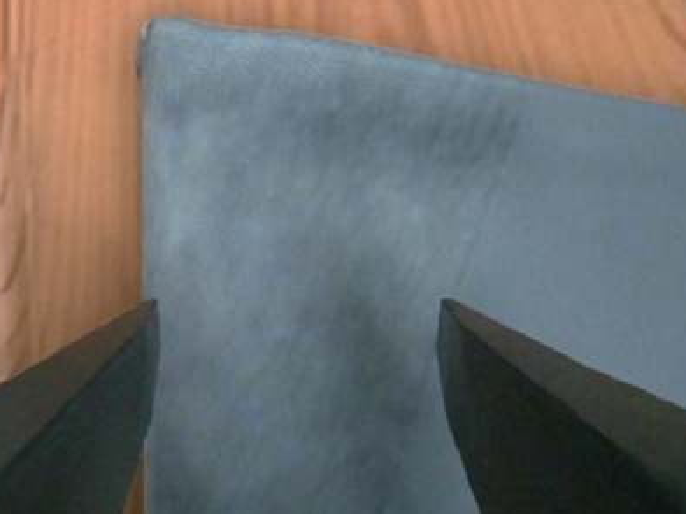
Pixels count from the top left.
What's the along-axis gap between the gripper tips and the point at (672, 23)?
A. 6 in B. 3 in

A

How far forward until the jaws are level with the point at (443, 149)?
A. 4 in B. 6 in C. 3 in

C

Say whether the arm needs to shift left or right to align with the point at (672, 23).
A. right B. left

A

